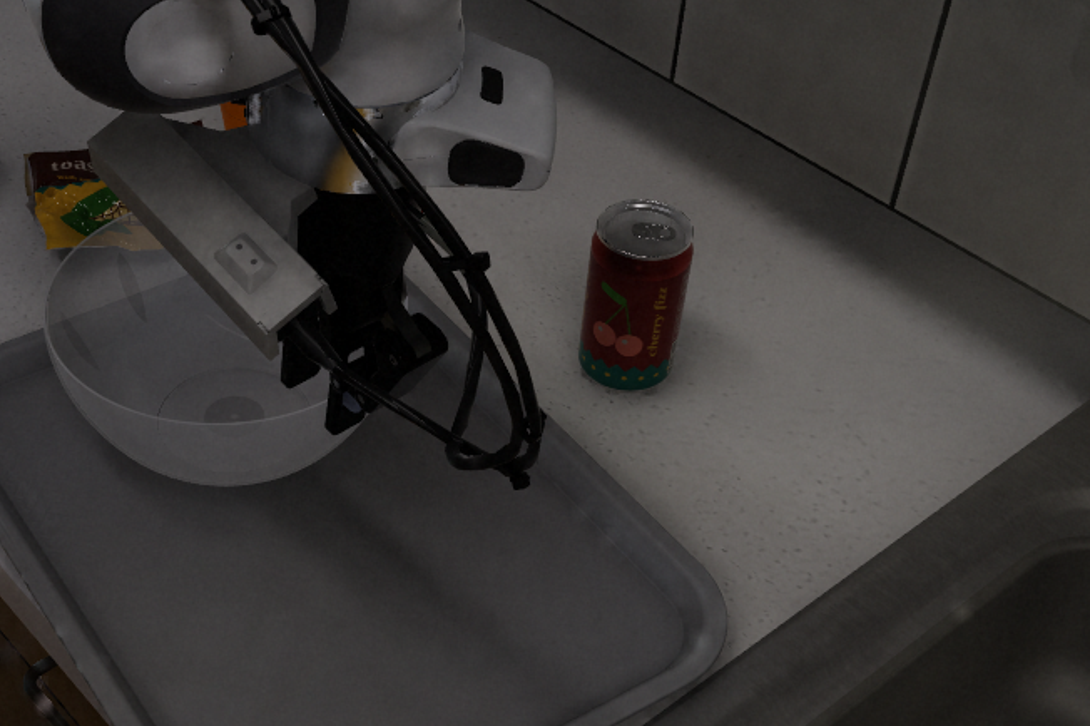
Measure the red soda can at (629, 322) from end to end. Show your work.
True size: about 11.3 cm
Edge pixels: (618, 392), (650, 200)
Apparent size = sqrt((650 - 618)^2 + (392 - 200)^2) = 195 px
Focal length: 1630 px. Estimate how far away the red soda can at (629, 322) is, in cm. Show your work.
Depth = focal length * true size / apparent size = 1630 * 11.3 / 195 = 94.5 cm
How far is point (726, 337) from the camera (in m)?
1.006
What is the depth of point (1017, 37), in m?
0.961
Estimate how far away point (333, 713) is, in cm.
80.0
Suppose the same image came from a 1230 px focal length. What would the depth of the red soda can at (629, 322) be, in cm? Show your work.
Depth = focal length * true size / apparent size = 1230 * 11.3 / 195 = 71.3 cm
